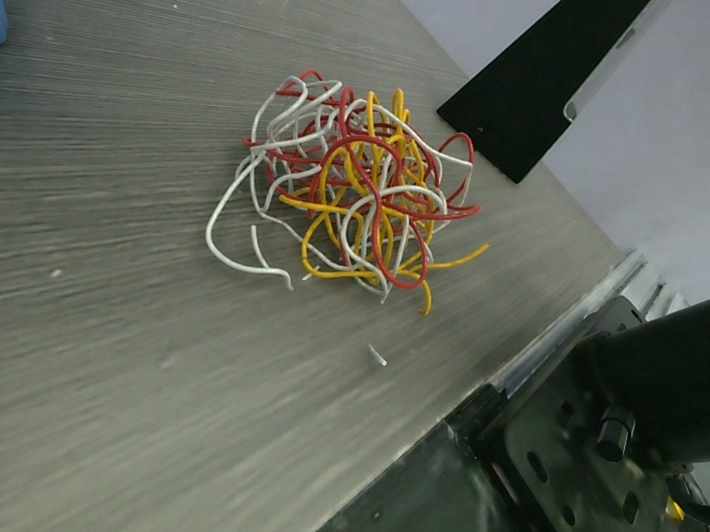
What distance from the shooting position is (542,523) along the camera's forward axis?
11.8 cm

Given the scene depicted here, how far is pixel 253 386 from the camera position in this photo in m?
0.116

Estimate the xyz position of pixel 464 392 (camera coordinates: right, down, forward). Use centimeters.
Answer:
(5.2, 6.0, 15.9)

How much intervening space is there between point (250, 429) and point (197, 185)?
106 millimetres

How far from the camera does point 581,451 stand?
14.0 centimetres

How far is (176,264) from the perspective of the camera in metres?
0.126

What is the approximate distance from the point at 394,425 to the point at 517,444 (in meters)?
0.046

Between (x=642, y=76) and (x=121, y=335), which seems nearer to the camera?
(x=121, y=335)

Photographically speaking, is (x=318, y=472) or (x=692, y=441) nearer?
(x=318, y=472)

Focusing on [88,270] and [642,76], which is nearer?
[88,270]

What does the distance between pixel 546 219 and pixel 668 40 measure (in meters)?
0.244

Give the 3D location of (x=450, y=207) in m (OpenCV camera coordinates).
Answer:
(0.047, -0.029, 0.165)

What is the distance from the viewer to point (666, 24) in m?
0.350

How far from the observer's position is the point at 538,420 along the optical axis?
0.138 metres

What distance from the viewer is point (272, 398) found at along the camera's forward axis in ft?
0.384

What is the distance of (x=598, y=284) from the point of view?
0.986 feet

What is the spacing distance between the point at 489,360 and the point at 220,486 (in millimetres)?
139

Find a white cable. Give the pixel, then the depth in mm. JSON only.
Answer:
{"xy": [258, 253], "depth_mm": 141}

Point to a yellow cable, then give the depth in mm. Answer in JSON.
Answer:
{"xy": [340, 272], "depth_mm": 148}

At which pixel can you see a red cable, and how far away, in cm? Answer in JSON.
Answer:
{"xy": [374, 238], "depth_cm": 12.0}
